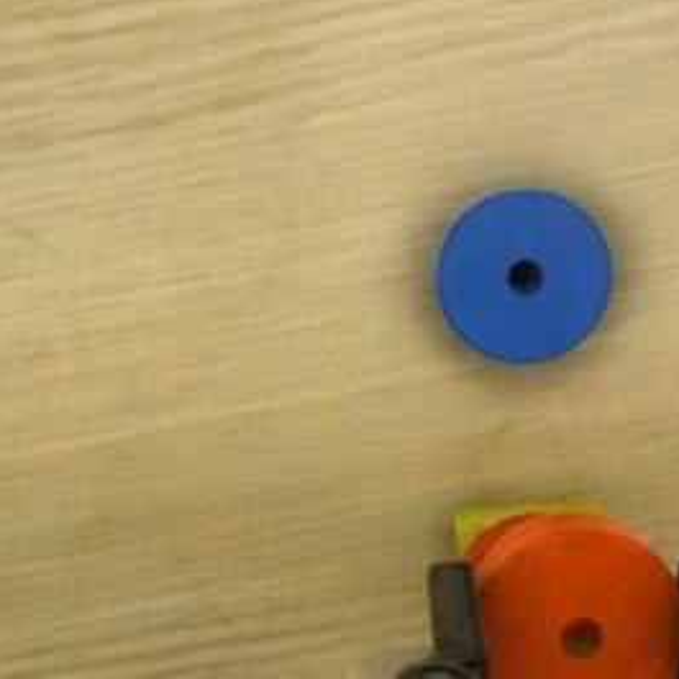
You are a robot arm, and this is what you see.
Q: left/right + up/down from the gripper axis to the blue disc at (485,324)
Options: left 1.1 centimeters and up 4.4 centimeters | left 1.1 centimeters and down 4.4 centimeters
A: left 1.1 centimeters and up 4.4 centimeters
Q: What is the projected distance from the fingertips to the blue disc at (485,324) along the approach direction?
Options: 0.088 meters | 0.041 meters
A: 0.041 meters
